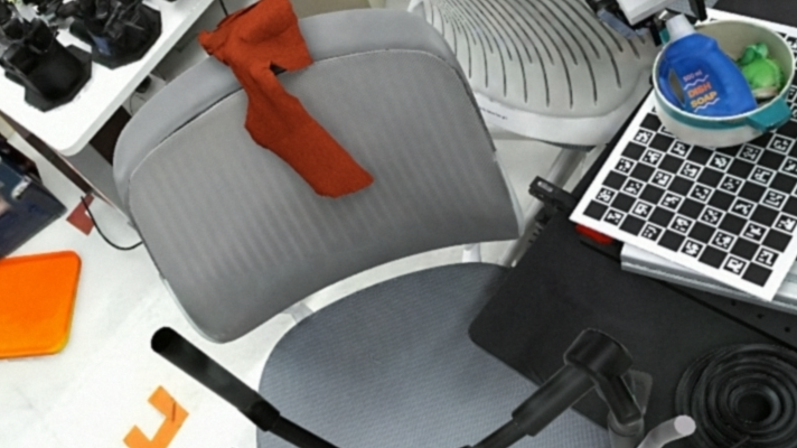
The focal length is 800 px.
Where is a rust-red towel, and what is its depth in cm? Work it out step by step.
Pixel: (268, 124)
Endpoints: (238, 10), (336, 197)
Apparent size = sqrt((336 - 238)**2 + (197 - 10)**2) = 211 px
Actual size ~ 24.9 cm
Distance = focal length * actual size / apparent size = 800 * 24.9 / 211 = 94.4 cm
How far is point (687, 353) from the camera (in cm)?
80.3
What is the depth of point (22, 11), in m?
1.669
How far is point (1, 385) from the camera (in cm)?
217.0
